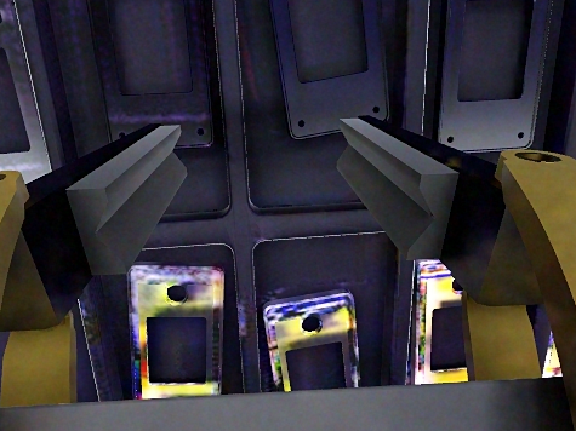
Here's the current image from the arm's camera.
- What depth does the camera see the spot at 127,298 at (centimetres)?
- That's 17.7 centimetres.
- So how far away from us is the spot at 154,197 in this picture (centimetres)?
- It's about 9.1 centimetres away.
- the depth at the spot at 180,361 (centimetres)?
- Somewhere near 19.2 centimetres.
- Say whether the spot at 429,291 sits closer to the lens than the spot at 475,328 does.
- no
